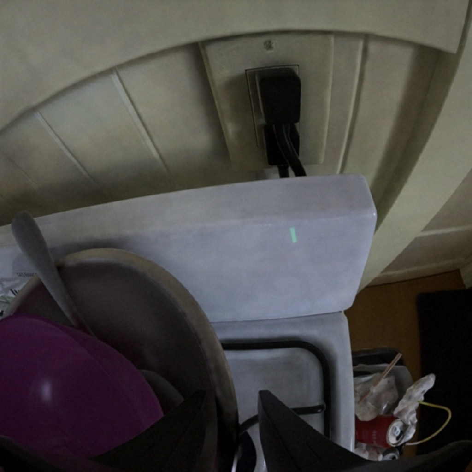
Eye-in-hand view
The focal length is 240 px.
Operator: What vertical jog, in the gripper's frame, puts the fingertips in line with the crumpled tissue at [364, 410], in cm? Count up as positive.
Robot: -23.5
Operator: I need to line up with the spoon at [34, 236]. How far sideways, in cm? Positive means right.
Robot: -13.0
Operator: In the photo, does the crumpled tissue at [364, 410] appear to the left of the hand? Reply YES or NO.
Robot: NO
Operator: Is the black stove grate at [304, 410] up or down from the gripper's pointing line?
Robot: down
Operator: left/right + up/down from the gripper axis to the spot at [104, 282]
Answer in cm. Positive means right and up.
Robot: (-8.8, 3.7)
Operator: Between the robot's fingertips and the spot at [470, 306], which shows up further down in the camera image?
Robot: the robot's fingertips
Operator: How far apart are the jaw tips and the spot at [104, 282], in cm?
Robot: 11.4
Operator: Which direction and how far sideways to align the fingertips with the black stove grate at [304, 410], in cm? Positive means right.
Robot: 5.0
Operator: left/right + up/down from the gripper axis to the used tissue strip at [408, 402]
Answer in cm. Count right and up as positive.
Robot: (29.7, -21.5)
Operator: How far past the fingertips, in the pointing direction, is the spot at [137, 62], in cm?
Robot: 3.5
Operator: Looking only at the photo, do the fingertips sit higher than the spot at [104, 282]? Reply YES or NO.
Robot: NO
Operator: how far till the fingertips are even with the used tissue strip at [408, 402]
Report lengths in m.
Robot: 0.197
